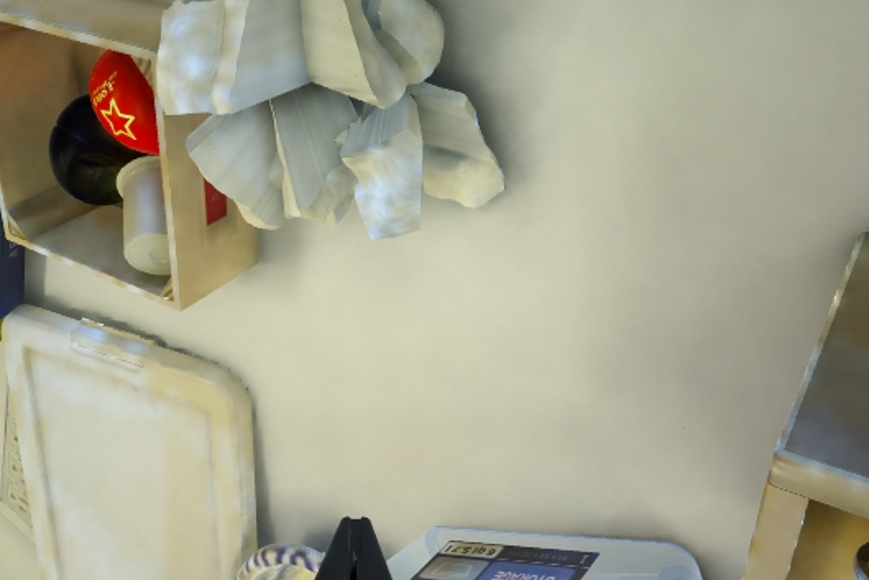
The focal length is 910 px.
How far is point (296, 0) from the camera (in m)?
0.330
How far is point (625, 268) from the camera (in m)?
0.379
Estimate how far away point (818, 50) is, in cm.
30.6
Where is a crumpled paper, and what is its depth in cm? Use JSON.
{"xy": [352, 91], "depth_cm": 33.4}
